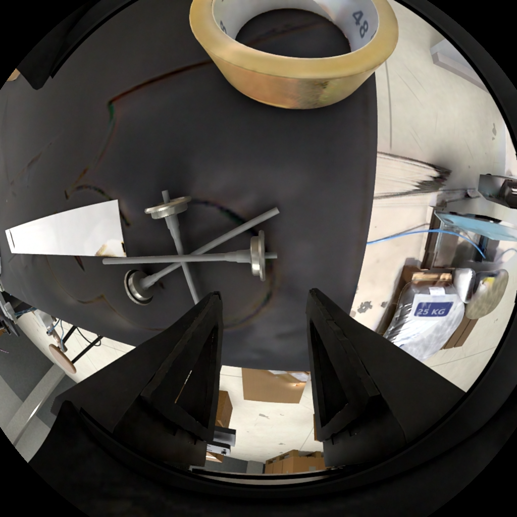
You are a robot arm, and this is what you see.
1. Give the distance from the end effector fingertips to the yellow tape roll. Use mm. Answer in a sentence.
I'd put it at 102 millimetres.
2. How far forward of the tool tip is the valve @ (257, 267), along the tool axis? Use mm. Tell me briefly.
Roughly 30 millimetres.
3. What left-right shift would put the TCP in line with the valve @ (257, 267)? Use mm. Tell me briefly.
Roughly 4 millimetres to the left.
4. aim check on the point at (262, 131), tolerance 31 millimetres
nope
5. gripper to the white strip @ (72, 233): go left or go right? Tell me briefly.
My answer: left.
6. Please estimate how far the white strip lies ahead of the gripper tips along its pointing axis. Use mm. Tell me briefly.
About 75 millimetres.
